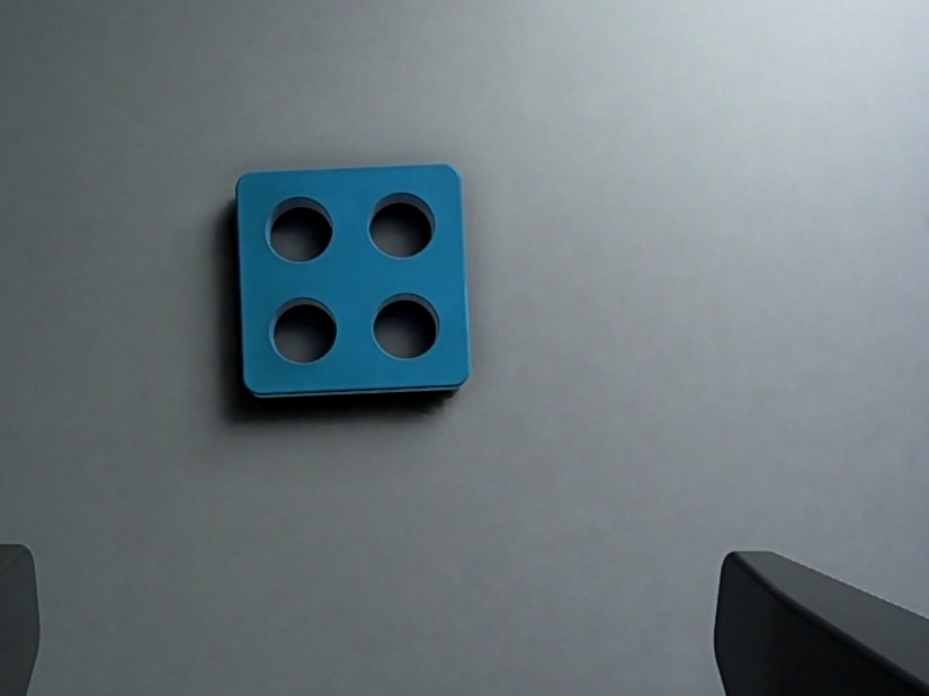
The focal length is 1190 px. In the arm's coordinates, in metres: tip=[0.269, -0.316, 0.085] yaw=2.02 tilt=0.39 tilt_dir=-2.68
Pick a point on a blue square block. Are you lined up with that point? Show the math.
Blue square block: pixel (353, 292)
Where the gripper would land: (373, 533)
Error right in the image ≈ -0.004 m
Error up in the image ≈ 0.047 m
Image right, in the arm's axes = (cos(yaw), sin(yaw)) = (cos(2.02), sin(2.02)) = (-0.434, 0.901)
Image up, in the arm's axes = (-sin(yaw), cos(yaw)) = (-0.901, -0.434)
Move = error right * image right + error up * image up = -0.004 * (-0.434, 0.901) + 0.047 * (-0.901, -0.434) = (-0.041, -0.024) m
Target = tip + move = (0.269, -0.316) + (-0.041, -0.024) = (0.228, -0.340) m
Distance to move = sqrt((-0.041)^2 + (-0.024)^2) = 0.048 m
Lined up (within 0.02 m)? 0.048 >= 0.02, so no
